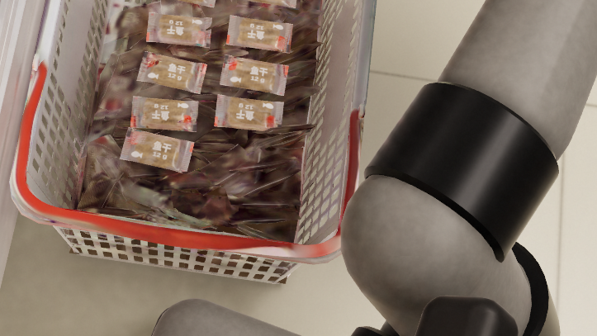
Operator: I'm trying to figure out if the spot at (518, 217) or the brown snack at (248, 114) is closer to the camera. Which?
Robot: spot at (518, 217)
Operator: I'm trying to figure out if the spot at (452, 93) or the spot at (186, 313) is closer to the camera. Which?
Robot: spot at (452, 93)
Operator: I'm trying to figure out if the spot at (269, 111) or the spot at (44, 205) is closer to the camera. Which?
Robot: spot at (44, 205)
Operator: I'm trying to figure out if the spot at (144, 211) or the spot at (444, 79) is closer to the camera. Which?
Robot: spot at (444, 79)
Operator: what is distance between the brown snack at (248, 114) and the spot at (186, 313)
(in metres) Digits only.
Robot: 0.27
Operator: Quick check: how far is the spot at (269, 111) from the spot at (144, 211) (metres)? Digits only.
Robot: 0.17
